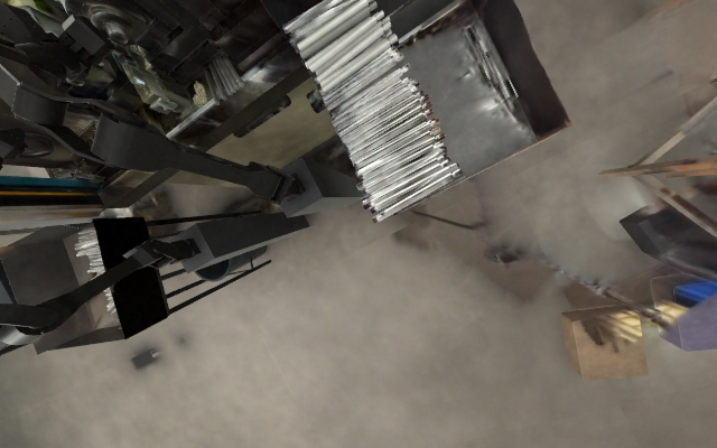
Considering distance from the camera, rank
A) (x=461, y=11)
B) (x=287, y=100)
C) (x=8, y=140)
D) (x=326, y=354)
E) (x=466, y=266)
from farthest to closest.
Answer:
(x=326, y=354), (x=466, y=266), (x=287, y=100), (x=461, y=11), (x=8, y=140)

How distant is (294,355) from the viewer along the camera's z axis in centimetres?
176.2

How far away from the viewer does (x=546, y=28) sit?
120.4cm

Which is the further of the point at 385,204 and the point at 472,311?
the point at 472,311

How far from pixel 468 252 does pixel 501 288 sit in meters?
0.310

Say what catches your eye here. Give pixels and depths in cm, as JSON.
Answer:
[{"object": "rod", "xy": [411, 123], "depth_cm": 39.3}]

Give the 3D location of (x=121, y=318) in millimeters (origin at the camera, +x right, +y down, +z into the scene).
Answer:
(-839, 335, 771)

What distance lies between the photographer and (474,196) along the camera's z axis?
1375mm

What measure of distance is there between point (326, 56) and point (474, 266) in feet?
4.679

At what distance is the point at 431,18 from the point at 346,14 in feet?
1.096

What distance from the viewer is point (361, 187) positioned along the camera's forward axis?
0.410m

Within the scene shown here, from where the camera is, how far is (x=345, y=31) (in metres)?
0.429

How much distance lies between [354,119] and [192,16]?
0.527m

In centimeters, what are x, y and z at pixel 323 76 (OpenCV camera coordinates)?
(-7.3, -30.4, 44.9)

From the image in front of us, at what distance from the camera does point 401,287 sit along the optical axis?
1532 millimetres

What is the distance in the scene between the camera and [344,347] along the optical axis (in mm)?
1671

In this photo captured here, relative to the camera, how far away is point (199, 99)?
2.222ft

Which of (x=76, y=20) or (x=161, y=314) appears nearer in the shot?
(x=76, y=20)
